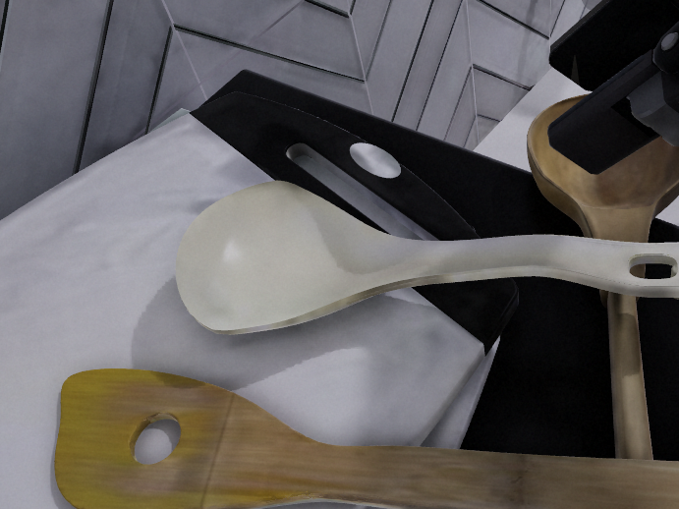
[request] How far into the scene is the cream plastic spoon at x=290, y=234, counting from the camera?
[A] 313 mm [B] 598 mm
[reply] A
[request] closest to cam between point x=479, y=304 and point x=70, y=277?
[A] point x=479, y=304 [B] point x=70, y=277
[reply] A
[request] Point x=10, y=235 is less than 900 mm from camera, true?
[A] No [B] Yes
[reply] B
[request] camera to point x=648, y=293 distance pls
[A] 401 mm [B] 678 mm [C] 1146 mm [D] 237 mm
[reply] D
